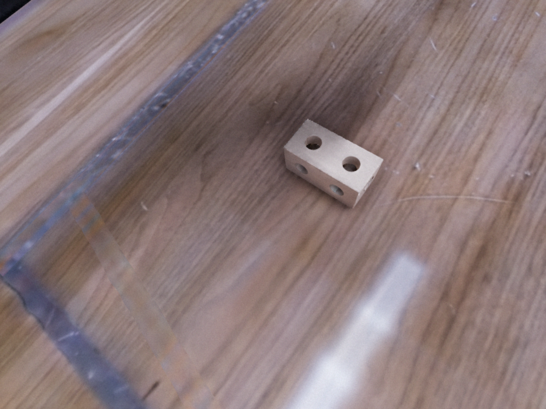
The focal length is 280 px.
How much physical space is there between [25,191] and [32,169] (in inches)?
0.90

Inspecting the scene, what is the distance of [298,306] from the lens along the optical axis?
0.182 metres

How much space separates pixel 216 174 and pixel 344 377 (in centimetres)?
16.7

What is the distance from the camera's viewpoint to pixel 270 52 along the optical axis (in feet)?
0.883

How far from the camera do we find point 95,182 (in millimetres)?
237

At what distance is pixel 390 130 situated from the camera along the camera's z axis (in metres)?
0.223

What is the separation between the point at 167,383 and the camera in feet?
0.572

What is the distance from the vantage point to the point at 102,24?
315 millimetres

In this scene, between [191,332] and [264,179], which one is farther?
[264,179]

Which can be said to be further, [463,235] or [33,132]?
[33,132]

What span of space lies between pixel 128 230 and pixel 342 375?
182mm

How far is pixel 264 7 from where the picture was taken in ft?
0.965

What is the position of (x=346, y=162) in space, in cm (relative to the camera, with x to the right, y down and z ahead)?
(5.1, -2.9, 19.1)

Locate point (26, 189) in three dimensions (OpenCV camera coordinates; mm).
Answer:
(-216, -13, 242)

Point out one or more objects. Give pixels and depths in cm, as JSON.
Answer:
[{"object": "wooden block", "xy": [330, 172], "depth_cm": 18.1}]

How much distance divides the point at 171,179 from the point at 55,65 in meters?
0.211

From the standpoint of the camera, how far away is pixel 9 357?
0.191 metres

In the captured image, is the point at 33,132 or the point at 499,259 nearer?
the point at 499,259
